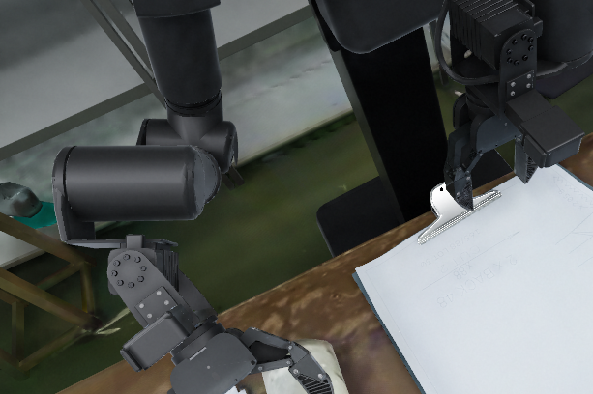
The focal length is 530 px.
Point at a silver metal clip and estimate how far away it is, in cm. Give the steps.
Pixel: (446, 209)
Edges: (439, 184), (461, 220)
Size in the image = sqrt((461 - 439)**2 + (220 - 184)**2) = 42 px
Real size ~ 6.4 cm
Depth = focal length * real size / size in the image = 530 * 6.4 / 42 = 80.8 cm
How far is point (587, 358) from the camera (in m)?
0.643
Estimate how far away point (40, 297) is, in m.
1.737
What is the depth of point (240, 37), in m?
1.676
